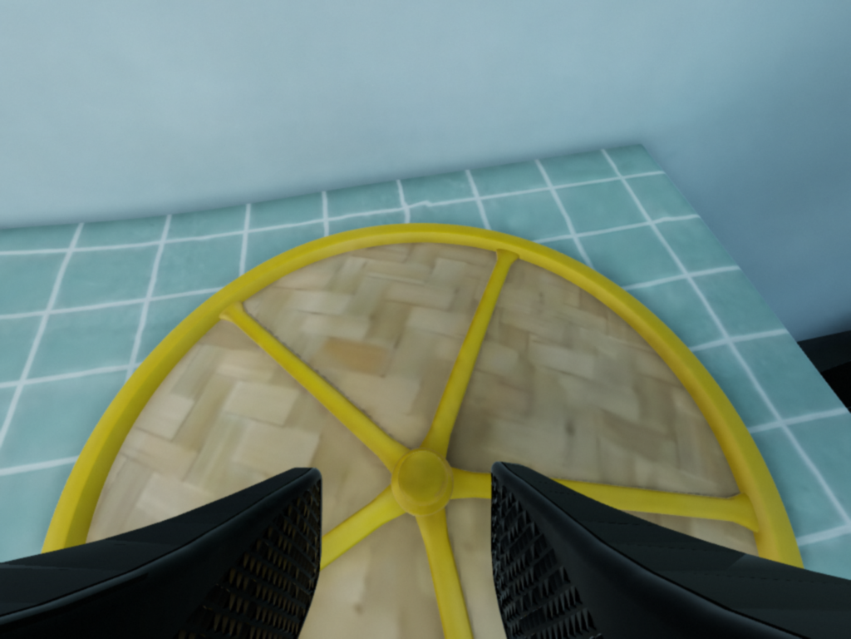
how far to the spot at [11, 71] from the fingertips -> 22.5 cm
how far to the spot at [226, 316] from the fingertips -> 12.5 cm
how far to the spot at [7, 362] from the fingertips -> 21.1 cm
